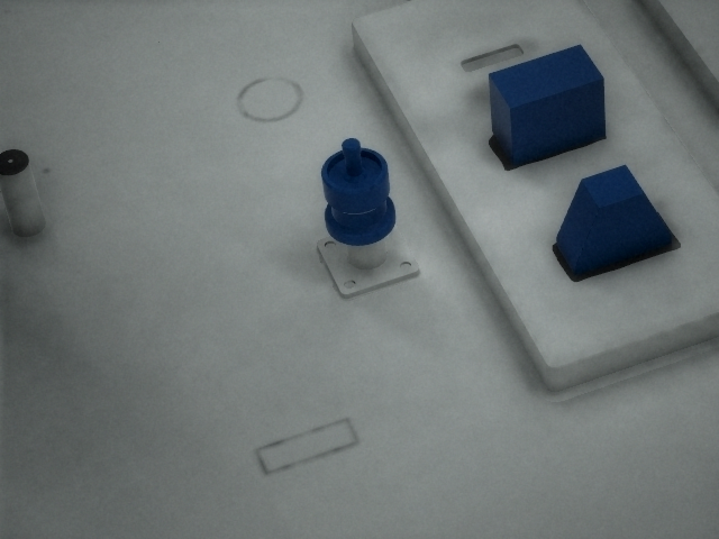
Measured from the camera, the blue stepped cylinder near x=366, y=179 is 45.9 cm away.
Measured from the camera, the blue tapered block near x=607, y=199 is 44.8 cm away.
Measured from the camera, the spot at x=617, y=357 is 44.6 cm away.
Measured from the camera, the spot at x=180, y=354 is 46.5 cm away.
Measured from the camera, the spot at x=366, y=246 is 46.9 cm away.
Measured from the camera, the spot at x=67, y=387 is 46.2 cm away.
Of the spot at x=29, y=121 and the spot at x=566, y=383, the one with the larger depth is the spot at x=29, y=121.
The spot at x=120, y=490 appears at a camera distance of 44.2 cm.
